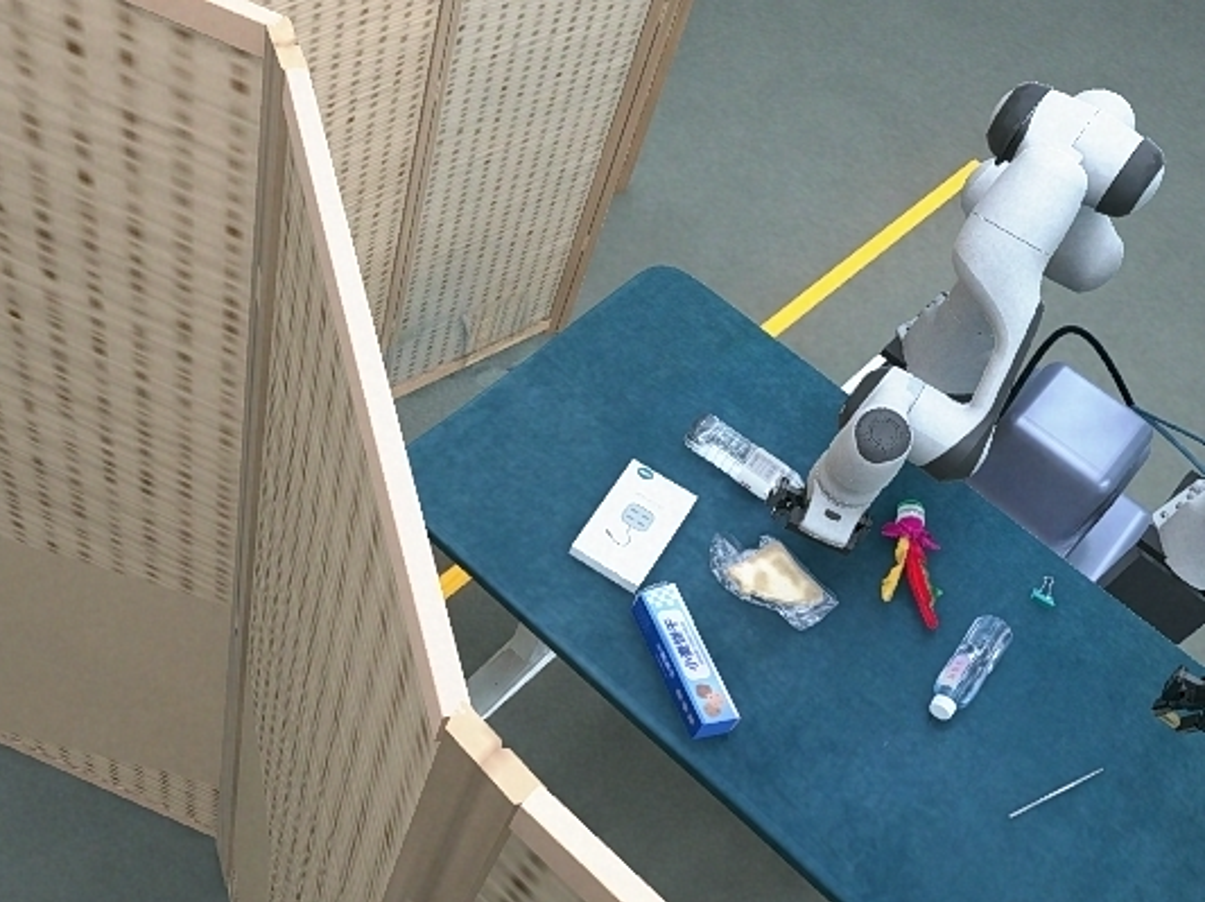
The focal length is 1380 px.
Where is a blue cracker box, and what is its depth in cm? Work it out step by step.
Location: (670, 634)
Opposite edges: (648, 586), (718, 734)
Size in the image = sqrt((718 - 648)^2 + (734 - 586)^2) = 164 px
Actual size ≈ 22.0 cm
Depth = focal length * actual size / size in the image = 1380 * 22.0 / 164 = 185.1 cm
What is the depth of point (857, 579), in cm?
204.7
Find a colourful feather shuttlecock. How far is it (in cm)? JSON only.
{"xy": [919, 573], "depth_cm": 204.6}
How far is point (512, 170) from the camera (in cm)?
260.0
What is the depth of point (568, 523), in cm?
201.5
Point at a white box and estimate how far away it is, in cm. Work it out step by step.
Location: (629, 532)
Opposite edges: (601, 503), (666, 546)
Size in the image = sqrt((666 - 601)^2 + (546 - 503)^2) = 78 px
Actual size ≈ 11.2 cm
Depth = focal length * actual size / size in the image = 1380 * 11.2 / 78 = 198.2 cm
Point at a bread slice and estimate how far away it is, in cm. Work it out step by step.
Location: (758, 584)
Opposite edges: (721, 532), (813, 625)
Size in the image = sqrt((813 - 721)^2 + (625 - 532)^2) = 131 px
Actual size ≈ 18.6 cm
Depth = focal length * actual size / size in the image = 1380 * 18.6 / 131 = 195.9 cm
